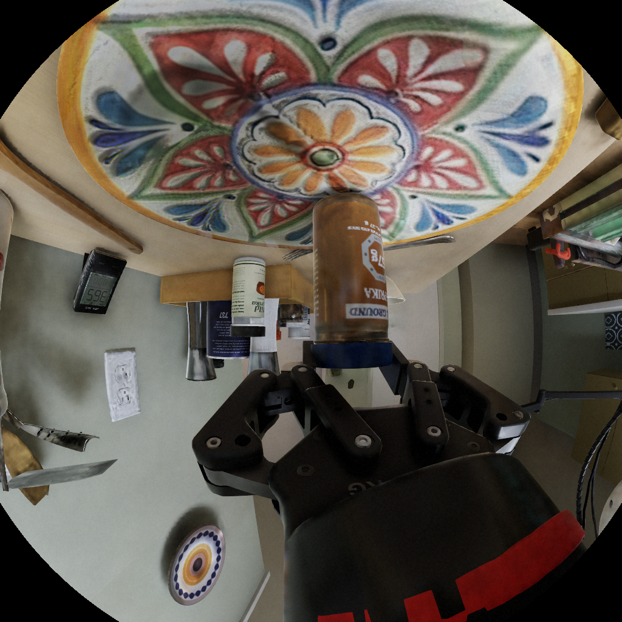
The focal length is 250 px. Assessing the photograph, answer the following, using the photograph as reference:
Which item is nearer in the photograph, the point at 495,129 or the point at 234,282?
the point at 495,129

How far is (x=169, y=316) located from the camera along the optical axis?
460mm

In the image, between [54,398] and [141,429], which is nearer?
[54,398]

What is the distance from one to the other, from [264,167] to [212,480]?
6.13 inches

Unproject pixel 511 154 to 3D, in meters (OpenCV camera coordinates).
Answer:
(0.102, -0.080, 0.082)

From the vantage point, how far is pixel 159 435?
0.391m

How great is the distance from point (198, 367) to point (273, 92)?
0.460m

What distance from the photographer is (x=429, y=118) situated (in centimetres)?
8.2

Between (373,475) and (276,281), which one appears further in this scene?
(276,281)

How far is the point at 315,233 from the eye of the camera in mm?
155

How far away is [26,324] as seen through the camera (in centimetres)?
16.4

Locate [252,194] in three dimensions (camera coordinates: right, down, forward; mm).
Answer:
(-41, -81, 160)

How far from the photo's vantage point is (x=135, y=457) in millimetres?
319

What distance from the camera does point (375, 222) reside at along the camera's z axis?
0.148m

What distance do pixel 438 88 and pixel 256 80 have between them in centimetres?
7.2

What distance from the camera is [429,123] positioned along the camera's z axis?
85 mm

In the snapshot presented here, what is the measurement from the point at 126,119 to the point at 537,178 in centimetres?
21.1
